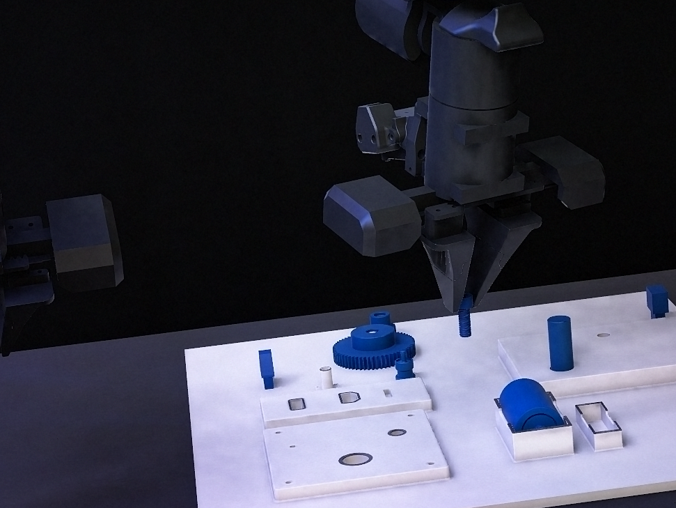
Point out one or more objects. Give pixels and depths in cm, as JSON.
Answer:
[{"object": "blue large gear", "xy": [358, 355], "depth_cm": 142.7}, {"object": "blue small bolt", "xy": [462, 316], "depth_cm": 128.8}, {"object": "blue small angular block", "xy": [264, 371], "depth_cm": 140.0}, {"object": "blue stepped cylinder", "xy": [406, 372], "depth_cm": 138.8}]

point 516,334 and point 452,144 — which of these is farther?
point 516,334

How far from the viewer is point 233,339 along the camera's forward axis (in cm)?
155.1

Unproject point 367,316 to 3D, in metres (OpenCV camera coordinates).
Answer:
(0.025, 0.051, 1.577)

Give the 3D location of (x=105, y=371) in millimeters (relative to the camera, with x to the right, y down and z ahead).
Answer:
(-182, 92, 1506)

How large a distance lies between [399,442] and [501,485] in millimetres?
91

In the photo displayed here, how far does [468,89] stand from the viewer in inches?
46.82

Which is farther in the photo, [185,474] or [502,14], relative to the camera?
[185,474]

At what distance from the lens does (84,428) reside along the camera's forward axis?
138.4cm

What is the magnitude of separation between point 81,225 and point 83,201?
21mm

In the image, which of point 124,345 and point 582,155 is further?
point 124,345

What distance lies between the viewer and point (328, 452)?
1.246 metres

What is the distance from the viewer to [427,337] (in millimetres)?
1484

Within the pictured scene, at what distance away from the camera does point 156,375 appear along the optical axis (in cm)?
148.4

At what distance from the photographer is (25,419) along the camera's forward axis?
4.645 ft

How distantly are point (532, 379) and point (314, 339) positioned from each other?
23.6 centimetres

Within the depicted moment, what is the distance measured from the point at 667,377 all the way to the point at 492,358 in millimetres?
146

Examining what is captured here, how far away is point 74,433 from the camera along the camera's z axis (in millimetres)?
1375
